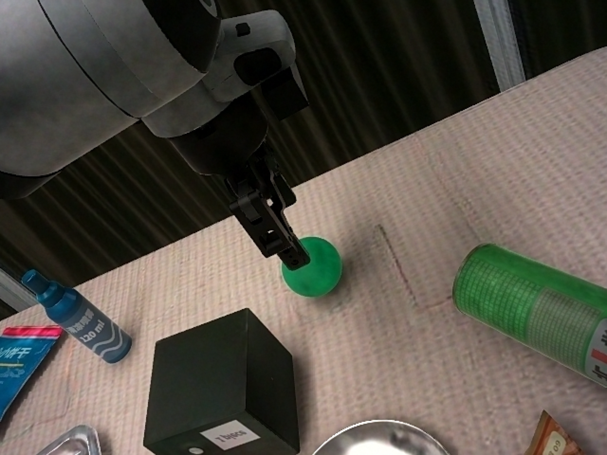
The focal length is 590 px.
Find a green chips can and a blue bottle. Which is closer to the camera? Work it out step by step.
Green chips can: pixel (481, 288), depth ~ 46.1 cm
Blue bottle: pixel (111, 351), depth ~ 67.9 cm
Depths: 46.1 < 67.9
Closer: green chips can
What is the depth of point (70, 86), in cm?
29.6
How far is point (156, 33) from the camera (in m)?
0.292
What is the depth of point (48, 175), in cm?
34.4
